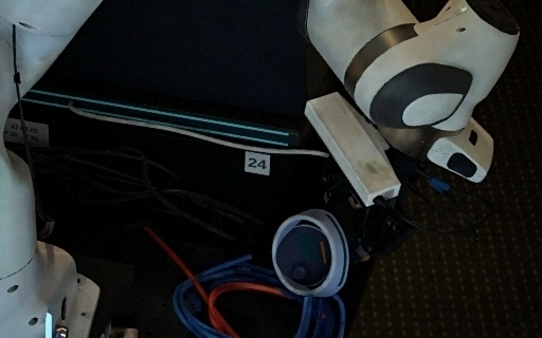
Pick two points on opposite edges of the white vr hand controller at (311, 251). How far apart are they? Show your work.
Real span ≈ 9.6 cm
Endpoints: (300, 295), (322, 209)
Span in pixels = √((322 − 300)² + (295 − 209)²) = 89 px
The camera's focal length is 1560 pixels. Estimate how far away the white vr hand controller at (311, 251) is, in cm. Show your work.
Distance = focal length × real span / span in pixels = 1560 × 9.6 / 89 = 168.3 cm
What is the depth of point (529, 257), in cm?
291.3
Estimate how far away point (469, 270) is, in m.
2.87
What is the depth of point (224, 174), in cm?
180.5
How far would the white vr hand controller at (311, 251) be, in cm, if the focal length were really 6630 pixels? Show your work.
Distance = focal length × real span / span in pixels = 6630 × 9.6 / 89 = 715.1 cm
